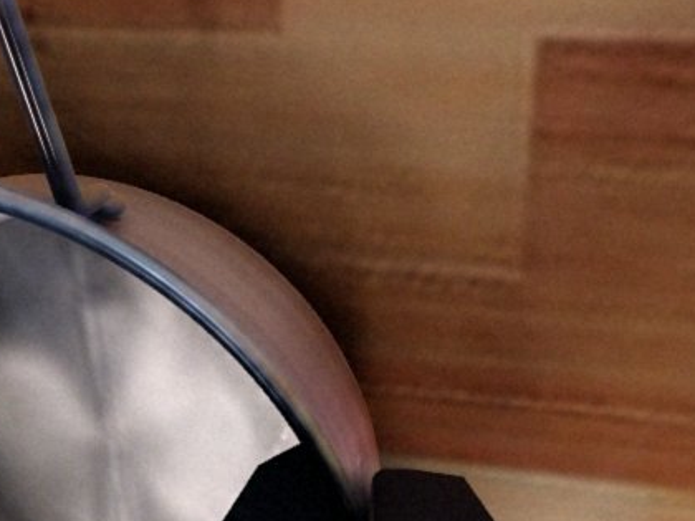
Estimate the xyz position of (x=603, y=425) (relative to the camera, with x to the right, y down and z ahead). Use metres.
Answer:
(0.035, 0.023, 0.109)

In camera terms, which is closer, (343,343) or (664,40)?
(664,40)

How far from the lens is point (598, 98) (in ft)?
0.308

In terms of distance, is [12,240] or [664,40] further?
[12,240]

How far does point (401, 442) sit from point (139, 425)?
0.040m

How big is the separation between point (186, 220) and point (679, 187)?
0.196ft

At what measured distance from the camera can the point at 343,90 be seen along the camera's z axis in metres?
0.101

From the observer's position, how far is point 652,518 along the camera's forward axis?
113 millimetres

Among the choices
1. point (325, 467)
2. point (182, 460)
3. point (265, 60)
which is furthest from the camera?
point (182, 460)

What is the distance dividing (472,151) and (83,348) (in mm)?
64

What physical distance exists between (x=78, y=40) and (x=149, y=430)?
0.057 metres

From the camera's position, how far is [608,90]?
0.093m

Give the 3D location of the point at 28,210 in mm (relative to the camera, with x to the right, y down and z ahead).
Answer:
(-30, -5, 79)

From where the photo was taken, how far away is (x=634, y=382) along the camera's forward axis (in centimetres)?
10.6

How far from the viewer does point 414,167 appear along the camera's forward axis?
0.102 meters

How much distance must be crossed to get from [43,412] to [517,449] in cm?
7.3

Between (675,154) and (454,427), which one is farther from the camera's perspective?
(454,427)

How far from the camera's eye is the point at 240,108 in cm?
10.5

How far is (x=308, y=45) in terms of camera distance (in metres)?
0.100

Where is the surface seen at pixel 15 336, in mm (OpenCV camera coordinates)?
(-50, 12, 123)

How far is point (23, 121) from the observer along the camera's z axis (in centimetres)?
11.3

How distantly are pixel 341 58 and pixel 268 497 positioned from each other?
0.052m

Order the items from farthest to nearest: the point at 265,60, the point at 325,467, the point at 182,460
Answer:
the point at 182,460 > the point at 265,60 > the point at 325,467
